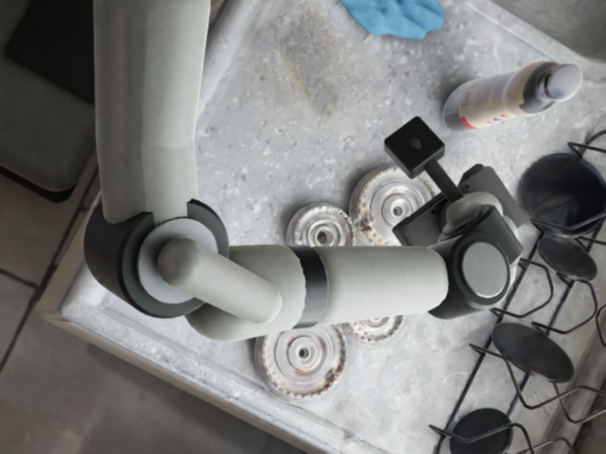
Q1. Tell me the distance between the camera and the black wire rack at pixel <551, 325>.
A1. approx. 1.57 metres

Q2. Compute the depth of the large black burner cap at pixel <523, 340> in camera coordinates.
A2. approx. 1.53 metres

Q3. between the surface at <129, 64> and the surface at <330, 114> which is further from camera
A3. the surface at <330, 114>

